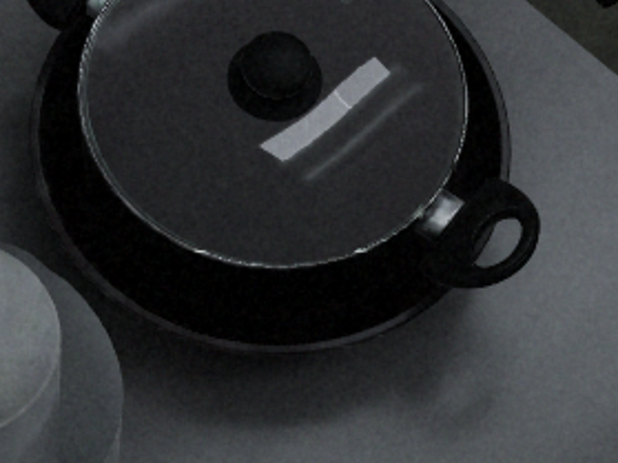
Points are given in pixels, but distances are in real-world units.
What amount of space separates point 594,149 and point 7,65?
1.297 feet

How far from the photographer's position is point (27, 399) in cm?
211.6

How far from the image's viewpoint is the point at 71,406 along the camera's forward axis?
229.7 cm

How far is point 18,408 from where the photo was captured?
83.20 inches

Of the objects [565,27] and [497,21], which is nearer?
[497,21]

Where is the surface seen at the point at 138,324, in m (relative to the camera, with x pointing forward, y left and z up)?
(2.453, 0.110, -0.060)

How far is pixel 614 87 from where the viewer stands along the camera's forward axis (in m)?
2.562

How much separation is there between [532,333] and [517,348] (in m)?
0.016

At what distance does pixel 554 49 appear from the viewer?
2572 mm

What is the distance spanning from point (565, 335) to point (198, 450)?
25.4 centimetres

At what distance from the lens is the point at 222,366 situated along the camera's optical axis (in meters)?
2.444

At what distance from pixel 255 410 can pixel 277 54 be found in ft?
0.771

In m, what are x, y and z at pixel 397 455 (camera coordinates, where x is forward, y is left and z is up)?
(2.425, -0.056, -0.142)

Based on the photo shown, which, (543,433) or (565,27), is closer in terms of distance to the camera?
(543,433)

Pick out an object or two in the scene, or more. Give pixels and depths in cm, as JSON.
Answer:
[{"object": "glass pot lid", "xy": [322, 80], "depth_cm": 239.1}]

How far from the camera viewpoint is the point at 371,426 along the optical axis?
2433 mm

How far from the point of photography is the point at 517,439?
7.992 feet
